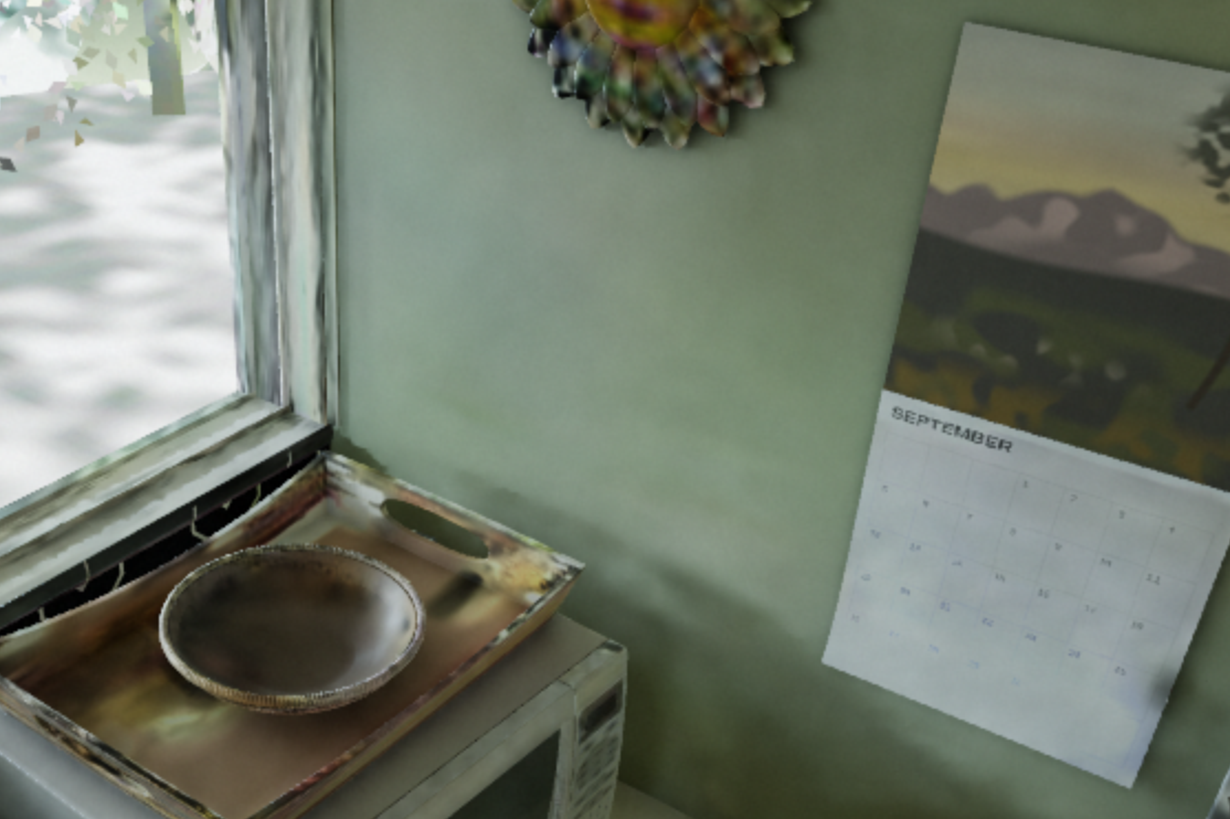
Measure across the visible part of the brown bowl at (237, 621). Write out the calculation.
Real size ≈ 24.9 cm
Edge pixels: (159, 629), (425, 629)
Size in pixels = 425 - 159 = 266 px
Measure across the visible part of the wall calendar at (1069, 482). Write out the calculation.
Real size ≈ 60.1 cm
Edge pixels: (1012, 739), (1164, 60)
Size in pixels = √((1164 - 1012)² + (739 - 60)²) = 696 px
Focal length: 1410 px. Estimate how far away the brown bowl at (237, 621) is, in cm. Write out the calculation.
Depth = focal length × real size / size in pixels = 1410 × 24.9 / 266 = 132.0 cm
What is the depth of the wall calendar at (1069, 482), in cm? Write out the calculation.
Depth = focal length × real size / size in pixels = 1410 × 60.1 / 696 = 121.8 cm
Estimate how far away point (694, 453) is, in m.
1.425
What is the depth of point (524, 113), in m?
1.367
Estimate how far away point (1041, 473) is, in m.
1.197
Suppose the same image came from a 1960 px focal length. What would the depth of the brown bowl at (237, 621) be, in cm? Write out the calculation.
Depth = focal length × real size / size in pixels = 1960 × 24.9 / 266 = 183.5 cm
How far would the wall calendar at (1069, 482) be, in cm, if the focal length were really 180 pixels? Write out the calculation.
Depth = focal length × real size / size in pixels = 180 × 60.1 / 696 = 15.5 cm
